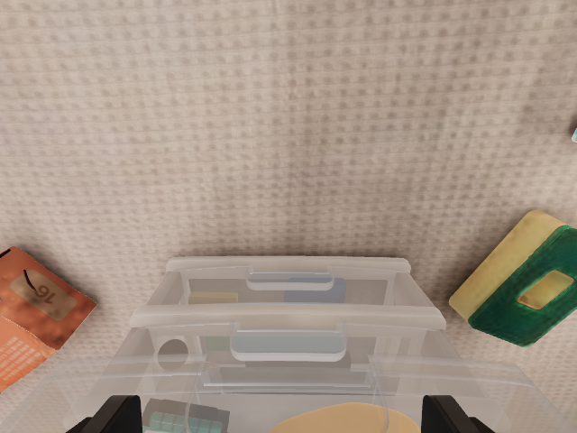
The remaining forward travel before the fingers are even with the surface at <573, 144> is 5 in.
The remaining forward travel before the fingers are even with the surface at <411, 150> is 5 in.
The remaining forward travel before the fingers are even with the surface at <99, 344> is 8 in.
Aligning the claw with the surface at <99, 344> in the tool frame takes 8 in to the left and 4 in down.
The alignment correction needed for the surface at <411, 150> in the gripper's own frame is 4 in to the right and 4 in up.
